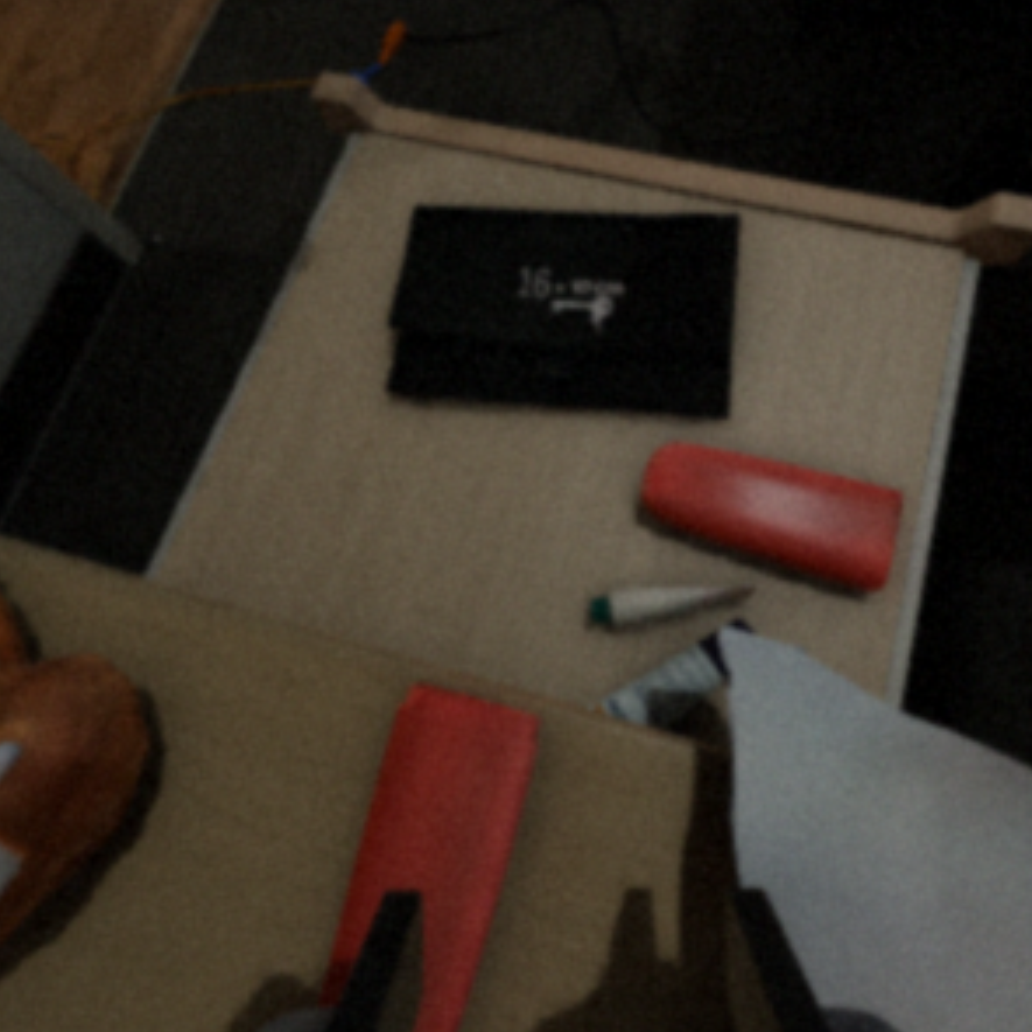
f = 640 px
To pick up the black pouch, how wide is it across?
I'd estimate 101 mm.
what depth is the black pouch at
About 317 mm from the camera.
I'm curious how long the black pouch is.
Roughly 165 mm at its longest.
